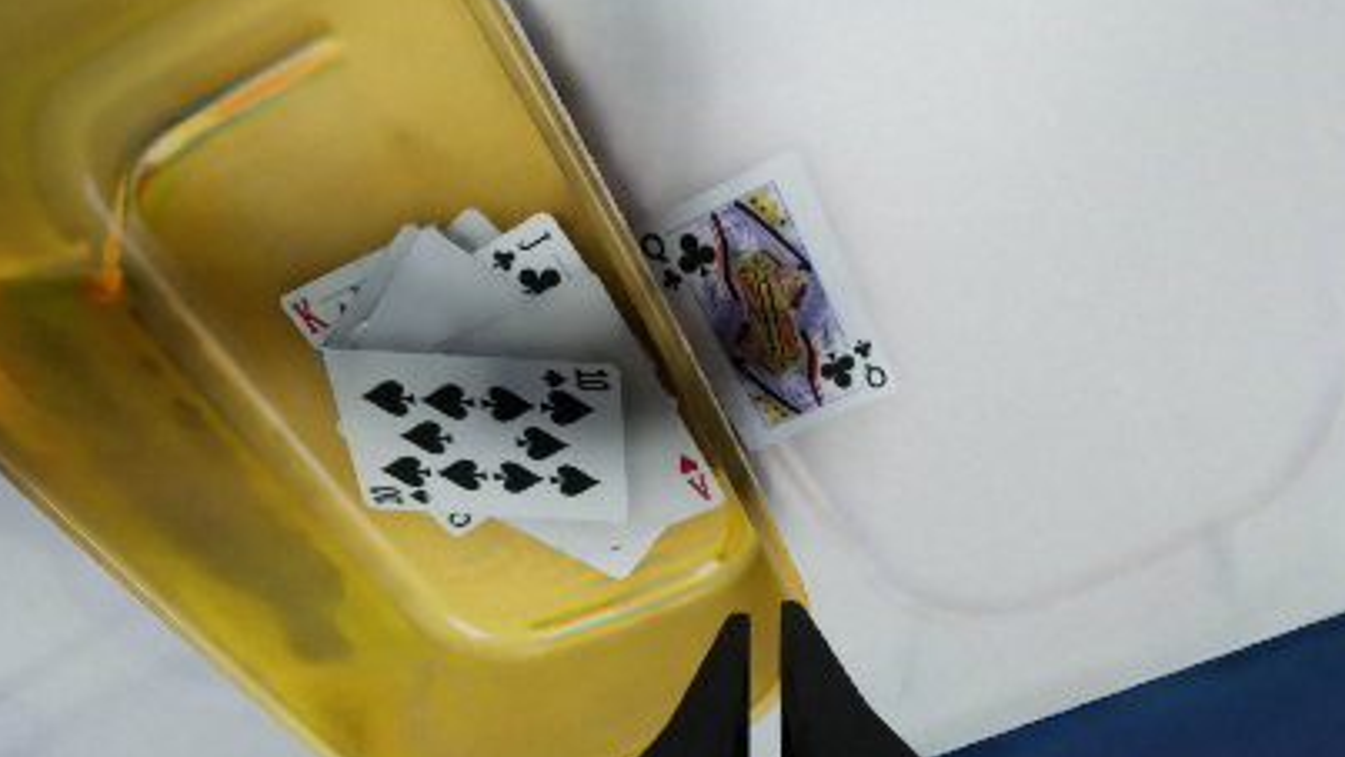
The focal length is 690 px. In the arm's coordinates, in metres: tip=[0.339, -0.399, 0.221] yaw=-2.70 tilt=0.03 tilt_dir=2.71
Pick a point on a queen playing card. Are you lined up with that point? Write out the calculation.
Queen playing card: pixel (772, 338)
Spot straight below the gripper: (753, 341)
Offset right in the picture ≈ 0.006 m
Offset up in the picture ≈ 0.001 m
Picture right, in the arm's axes = (cos(yaw), sin(yaw)) = (cos(-2.70), sin(-2.70)) = (-0.904, -0.427)
Picture up, in the arm's axes = (-sin(yaw), cos(yaw)) = (0.427, -0.904)
Move = offset right × picture right + offset up × picture up = 0.006 × (-0.904, -0.427) + 0.001 × (0.427, -0.904) = (-0.005, -0.003) m
Goal = tip + move = (0.339, -0.399) + (-0.005, -0.003) = (0.334, -0.402) m
Distance to move = √((-0.005)² + (-0.003)²) = 0.006 m
Lined up (within 0.02 m)? 0.006 < 0.02, so yes
